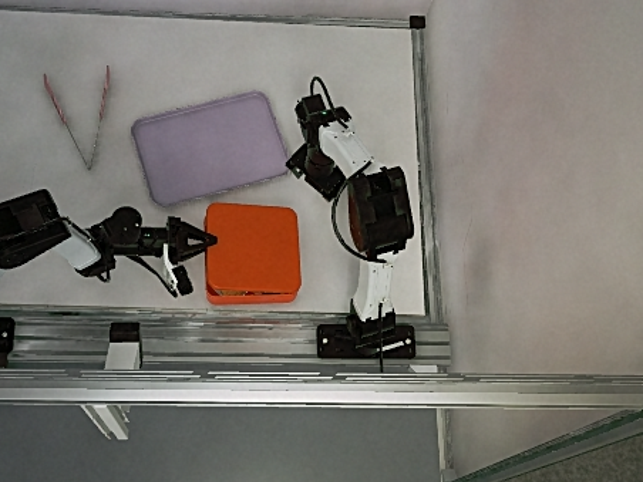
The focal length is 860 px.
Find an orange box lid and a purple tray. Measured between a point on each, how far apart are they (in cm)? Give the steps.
Orange box lid: pixel (258, 236), depth ≈ 173.7 cm
Purple tray: pixel (224, 154), depth ≈ 187.2 cm
Gap in the image plane ≈ 20.1 cm
Depth gap = 187.2 − 173.7 = 13.5 cm
Total distance = √(gap in the image plane² + depth gap²) = √(20.1² + 13.5²) = 24.2 cm
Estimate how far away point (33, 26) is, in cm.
195.0
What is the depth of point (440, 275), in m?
1.860
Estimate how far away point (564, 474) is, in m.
2.453
